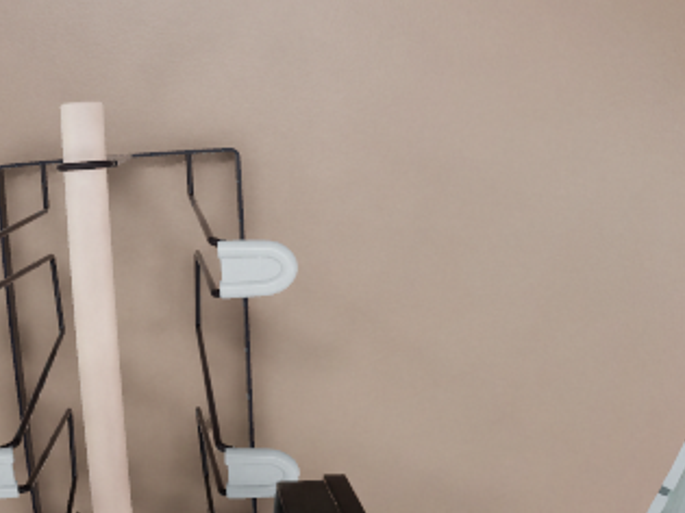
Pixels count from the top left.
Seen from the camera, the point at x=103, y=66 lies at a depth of 15.4 inches.
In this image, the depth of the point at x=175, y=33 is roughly 15.7 inches.
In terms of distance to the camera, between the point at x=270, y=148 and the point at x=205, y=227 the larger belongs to the point at x=270, y=148.
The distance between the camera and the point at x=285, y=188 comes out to 16.6 inches.
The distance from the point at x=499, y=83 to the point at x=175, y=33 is 7.3 inches.
